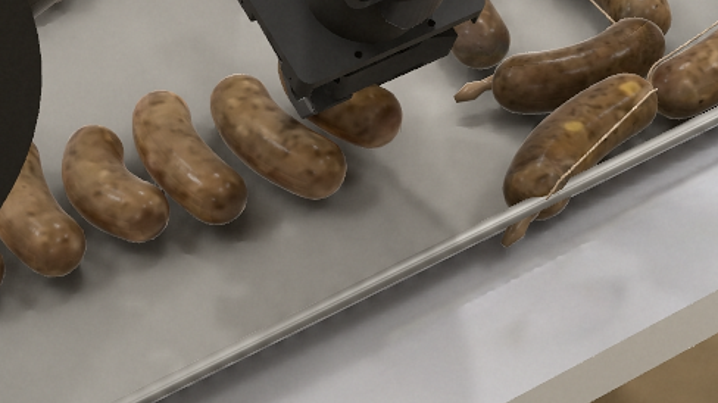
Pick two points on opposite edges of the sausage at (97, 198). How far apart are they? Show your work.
Real size ≈ 3.3 cm
Endpoints: (79, 213), (130, 172)
Apparent size = √((130 - 79)² + (213 - 172)²) = 65 px
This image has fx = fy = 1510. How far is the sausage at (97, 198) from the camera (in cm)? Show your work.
Depth = focal length · real size / apparent size = 1510 · 3.3 / 65 = 76.7 cm
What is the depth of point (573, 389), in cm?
67.2
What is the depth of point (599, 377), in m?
0.678
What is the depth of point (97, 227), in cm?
75.0
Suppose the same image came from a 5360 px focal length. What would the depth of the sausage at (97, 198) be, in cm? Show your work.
Depth = focal length · real size / apparent size = 5360 · 3.3 / 65 = 272.1 cm
